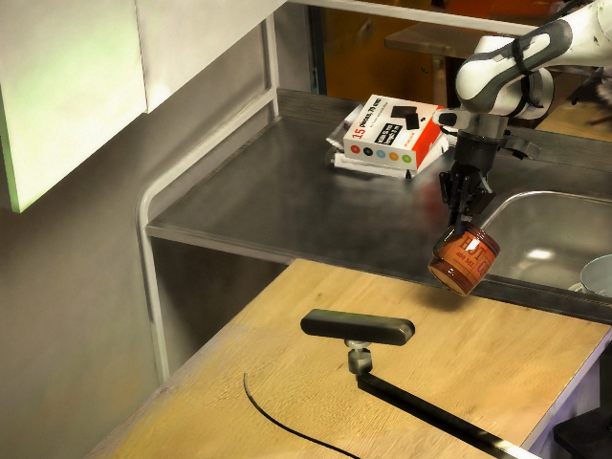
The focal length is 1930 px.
Which is the closer of the two, the surface at (535, 76) or the surface at (575, 234)? Reply in plain English.
The surface at (535, 76) sits closer.
Estimate depth: the surface at (223, 353). Reply in plain English.
Roughly 3.46 metres.
does the camera sit more than 5.3 metres from the surface at (312, 386)
nope
Quick one: depth of the surface at (257, 421)? Reply in plain English.
Maybe 3.26 metres.
Distance of the surface at (417, 376) from the lens? Reply in plain English.
It's about 3.34 metres away.
What's the as-the-crow-flies distance from the surface at (137, 34) to the surface at (257, 421)? Reply in plain English.
Around 0.68 metres, point to point.
